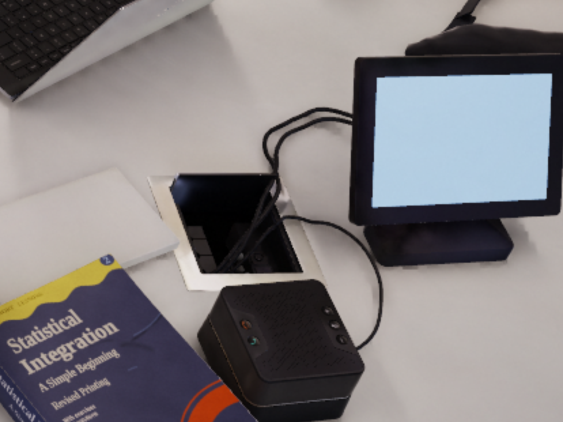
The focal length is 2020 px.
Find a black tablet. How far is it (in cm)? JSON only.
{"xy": [438, 203], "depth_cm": 213.2}
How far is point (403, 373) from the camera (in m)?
2.04
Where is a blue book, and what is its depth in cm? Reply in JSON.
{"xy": [79, 349], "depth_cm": 189.5}
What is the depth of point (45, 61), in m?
2.23
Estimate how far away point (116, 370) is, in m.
1.89
